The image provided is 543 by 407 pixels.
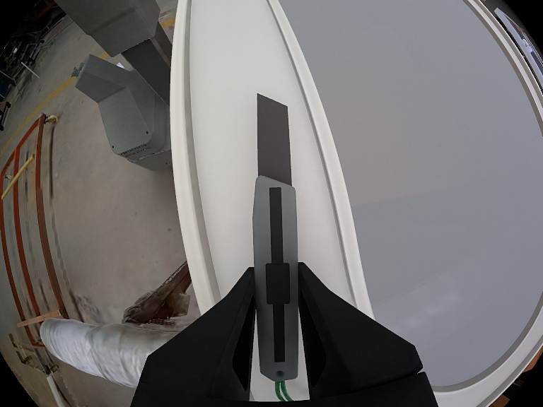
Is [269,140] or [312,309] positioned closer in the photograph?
[312,309]

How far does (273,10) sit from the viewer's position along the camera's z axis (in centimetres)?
16.0

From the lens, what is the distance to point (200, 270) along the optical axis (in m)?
0.132

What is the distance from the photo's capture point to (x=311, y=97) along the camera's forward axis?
0.147 meters

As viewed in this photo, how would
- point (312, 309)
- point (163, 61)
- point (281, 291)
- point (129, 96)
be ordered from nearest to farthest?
point (312, 309)
point (281, 291)
point (163, 61)
point (129, 96)

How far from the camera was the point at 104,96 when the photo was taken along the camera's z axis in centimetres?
56.7

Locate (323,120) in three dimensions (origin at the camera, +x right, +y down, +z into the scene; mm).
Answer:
(38, -61, 145)

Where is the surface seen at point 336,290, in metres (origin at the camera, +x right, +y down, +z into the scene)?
(0.048, 0.064, 0.144)

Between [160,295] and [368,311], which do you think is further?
[160,295]

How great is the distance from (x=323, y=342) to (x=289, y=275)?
0.050 meters

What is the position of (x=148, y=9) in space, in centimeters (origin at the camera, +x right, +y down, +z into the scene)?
(-33.2, -52.5, 33.4)

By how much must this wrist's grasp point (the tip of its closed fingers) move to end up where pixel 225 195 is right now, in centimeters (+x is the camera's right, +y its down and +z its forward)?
(-3.6, -4.4, 4.2)

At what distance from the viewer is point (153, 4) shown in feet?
1.168

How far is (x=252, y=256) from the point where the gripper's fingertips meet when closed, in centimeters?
4.1

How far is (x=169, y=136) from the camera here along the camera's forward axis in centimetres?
79.6

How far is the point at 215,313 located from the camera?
0.063m

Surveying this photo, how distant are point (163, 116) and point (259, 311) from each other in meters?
0.931

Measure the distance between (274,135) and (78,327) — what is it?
360 mm

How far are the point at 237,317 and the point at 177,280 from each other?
38.5cm

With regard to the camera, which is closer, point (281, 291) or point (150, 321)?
point (281, 291)

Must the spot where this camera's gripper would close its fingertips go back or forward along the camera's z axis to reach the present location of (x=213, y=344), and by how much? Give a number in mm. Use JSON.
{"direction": "back", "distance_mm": 64}

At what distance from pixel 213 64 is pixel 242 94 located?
49 mm

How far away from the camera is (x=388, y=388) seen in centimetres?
2.9

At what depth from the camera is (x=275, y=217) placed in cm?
10.6

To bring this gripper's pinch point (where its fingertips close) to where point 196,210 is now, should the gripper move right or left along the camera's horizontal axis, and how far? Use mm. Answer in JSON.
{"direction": "left", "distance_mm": 53}

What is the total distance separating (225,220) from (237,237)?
0.049ft

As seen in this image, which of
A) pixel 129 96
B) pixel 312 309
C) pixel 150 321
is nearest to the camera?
pixel 312 309
